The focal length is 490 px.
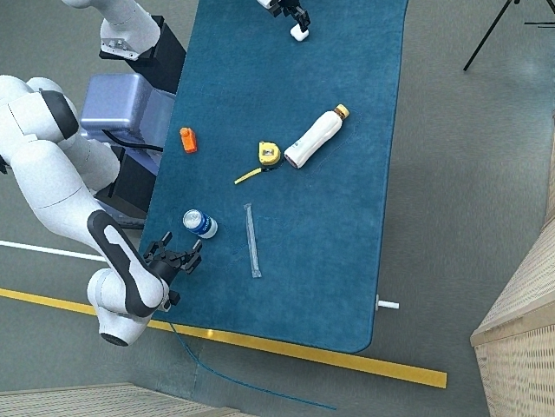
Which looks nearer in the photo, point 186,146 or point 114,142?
point 186,146

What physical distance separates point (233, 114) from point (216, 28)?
1.120 feet

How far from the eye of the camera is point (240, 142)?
152.1 cm

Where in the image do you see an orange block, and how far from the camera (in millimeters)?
[191,147], 1531 millimeters

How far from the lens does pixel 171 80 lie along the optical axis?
1.842m

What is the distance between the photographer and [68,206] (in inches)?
37.82

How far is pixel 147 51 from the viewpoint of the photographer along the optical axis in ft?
5.549

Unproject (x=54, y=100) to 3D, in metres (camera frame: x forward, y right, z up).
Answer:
(0.981, -0.444, 0.215)

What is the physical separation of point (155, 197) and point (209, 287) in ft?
1.123

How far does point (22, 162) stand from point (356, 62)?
3.261ft

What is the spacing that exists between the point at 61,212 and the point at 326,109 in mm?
833

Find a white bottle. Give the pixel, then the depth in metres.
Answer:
(325, 128), 1.399 metres

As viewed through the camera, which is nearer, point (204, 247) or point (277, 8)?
point (277, 8)

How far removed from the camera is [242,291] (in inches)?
54.33

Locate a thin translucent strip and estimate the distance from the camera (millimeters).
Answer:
(255, 271), 1380 millimeters

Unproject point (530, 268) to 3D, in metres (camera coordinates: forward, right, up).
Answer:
(1.513, 0.775, -0.182)

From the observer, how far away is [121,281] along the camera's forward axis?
1.026 meters

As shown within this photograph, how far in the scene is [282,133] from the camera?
4.908ft

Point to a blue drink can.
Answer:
(196, 218)

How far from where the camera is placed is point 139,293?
103.1cm

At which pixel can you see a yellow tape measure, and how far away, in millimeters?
(272, 155), 1445 millimeters

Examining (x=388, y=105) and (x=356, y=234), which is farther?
(x=388, y=105)
